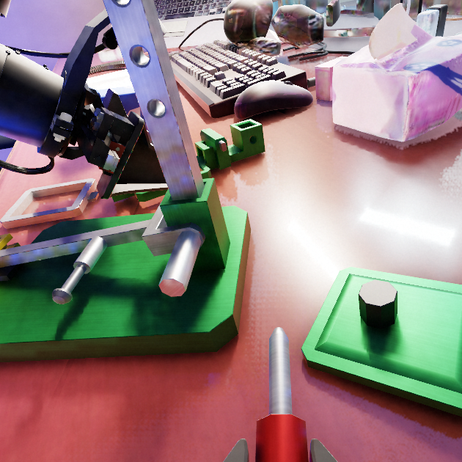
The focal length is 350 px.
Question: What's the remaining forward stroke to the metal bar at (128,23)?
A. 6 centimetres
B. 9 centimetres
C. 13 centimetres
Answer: A

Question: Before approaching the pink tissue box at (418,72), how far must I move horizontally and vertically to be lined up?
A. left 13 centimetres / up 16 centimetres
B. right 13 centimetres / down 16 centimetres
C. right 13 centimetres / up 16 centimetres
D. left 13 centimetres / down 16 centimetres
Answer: C

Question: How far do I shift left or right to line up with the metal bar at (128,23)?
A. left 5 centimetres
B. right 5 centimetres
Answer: A

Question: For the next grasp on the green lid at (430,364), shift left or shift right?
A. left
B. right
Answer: B

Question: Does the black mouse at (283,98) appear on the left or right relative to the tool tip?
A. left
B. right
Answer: B

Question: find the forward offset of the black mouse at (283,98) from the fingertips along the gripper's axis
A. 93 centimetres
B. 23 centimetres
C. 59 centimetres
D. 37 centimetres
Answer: D

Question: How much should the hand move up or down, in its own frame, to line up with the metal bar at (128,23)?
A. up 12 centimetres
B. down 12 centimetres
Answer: A

